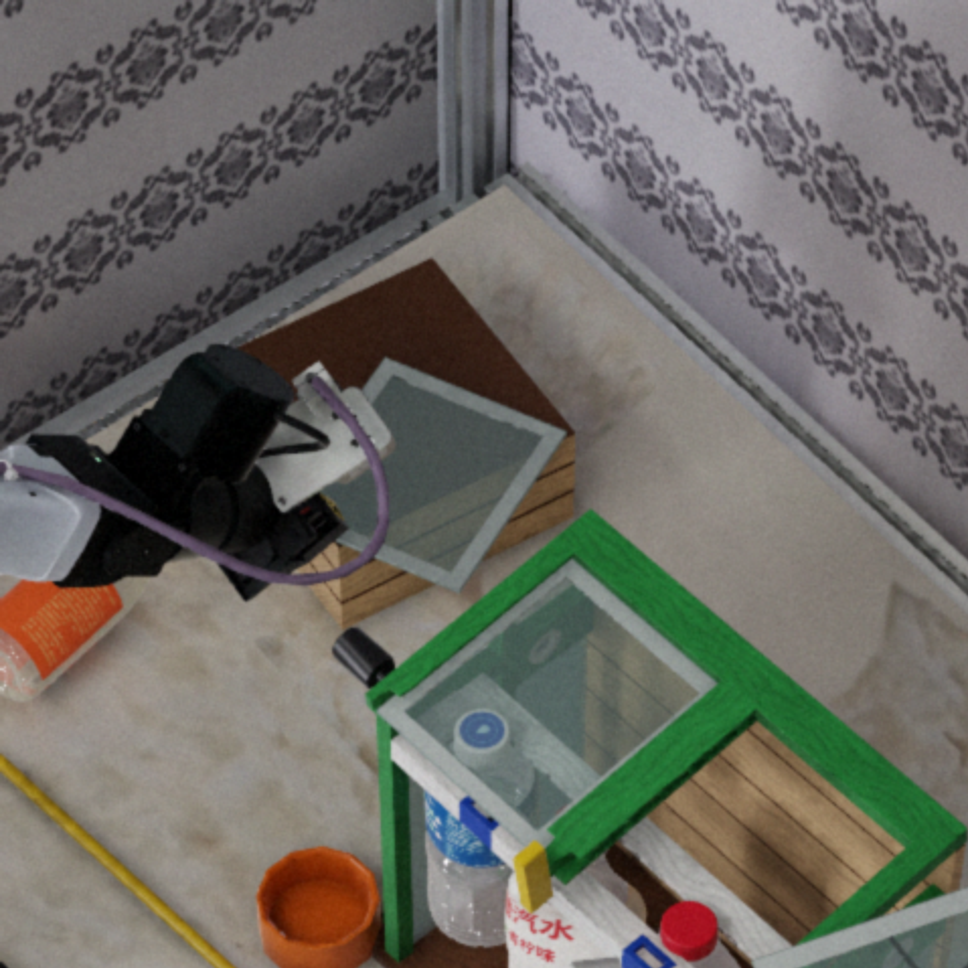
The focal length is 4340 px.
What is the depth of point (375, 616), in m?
2.695
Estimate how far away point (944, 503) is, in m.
2.745
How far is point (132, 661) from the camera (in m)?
2.670
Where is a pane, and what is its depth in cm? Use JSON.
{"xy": [533, 726], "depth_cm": 231.5}
